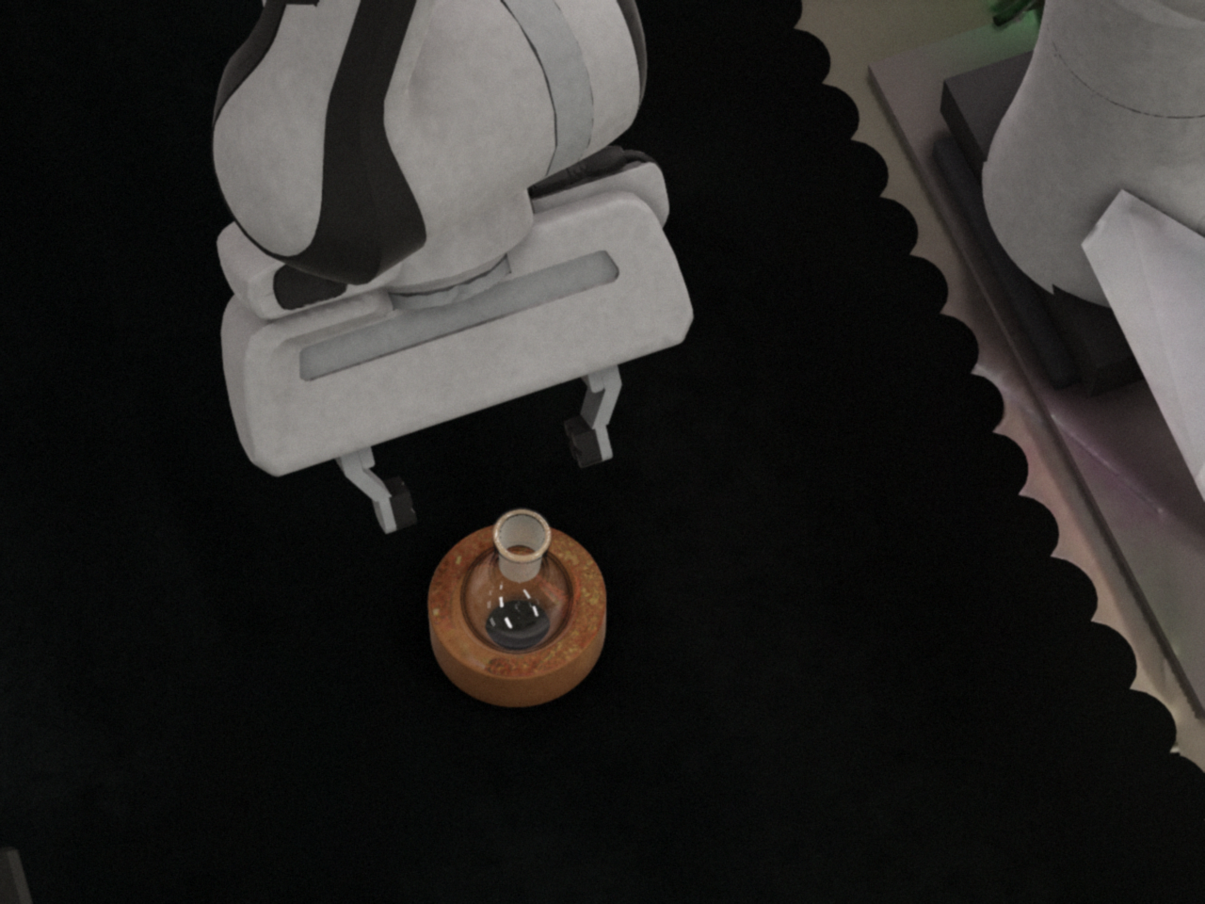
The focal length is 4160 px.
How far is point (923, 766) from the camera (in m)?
1.831
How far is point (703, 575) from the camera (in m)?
1.878
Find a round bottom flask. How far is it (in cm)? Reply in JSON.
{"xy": [518, 617], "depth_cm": 181.3}
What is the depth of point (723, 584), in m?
1.876
